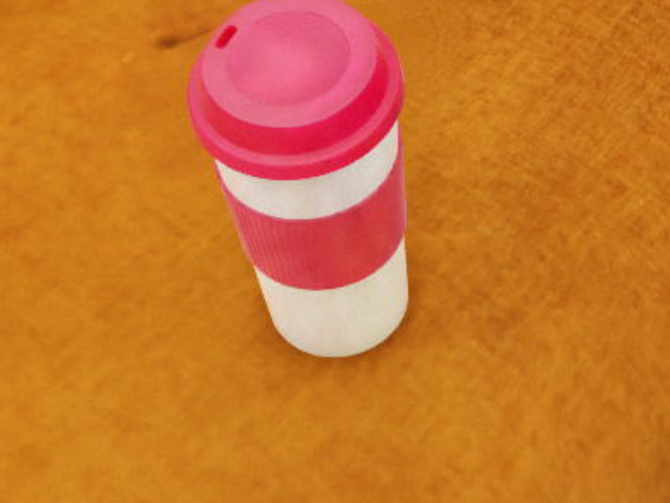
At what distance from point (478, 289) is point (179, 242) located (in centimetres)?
15.3

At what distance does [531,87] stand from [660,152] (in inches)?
3.01

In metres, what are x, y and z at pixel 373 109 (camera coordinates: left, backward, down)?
(-0.017, -1.101, -0.061)

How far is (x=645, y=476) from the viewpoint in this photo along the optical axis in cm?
122.2

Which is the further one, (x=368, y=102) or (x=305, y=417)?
(x=305, y=417)

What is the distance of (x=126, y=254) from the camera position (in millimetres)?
1275

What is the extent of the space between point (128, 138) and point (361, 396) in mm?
202

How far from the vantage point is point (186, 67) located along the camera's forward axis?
4.405ft

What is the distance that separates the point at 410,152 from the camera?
4.262 ft

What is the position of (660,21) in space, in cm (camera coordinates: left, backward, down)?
(-17.1, -133.9, -12.1)

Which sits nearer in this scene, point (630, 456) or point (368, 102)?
point (368, 102)

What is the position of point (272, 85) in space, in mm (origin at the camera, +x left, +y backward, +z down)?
(27, -1103, -72)

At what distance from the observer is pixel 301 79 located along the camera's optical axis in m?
1.104

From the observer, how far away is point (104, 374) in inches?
48.55

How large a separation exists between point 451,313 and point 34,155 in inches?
9.40

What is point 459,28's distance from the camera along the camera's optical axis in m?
1.348

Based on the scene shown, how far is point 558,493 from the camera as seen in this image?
3.958ft

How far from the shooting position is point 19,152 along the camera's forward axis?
1318 millimetres

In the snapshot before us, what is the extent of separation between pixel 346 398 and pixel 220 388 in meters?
0.061

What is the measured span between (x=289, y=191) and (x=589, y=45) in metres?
0.280
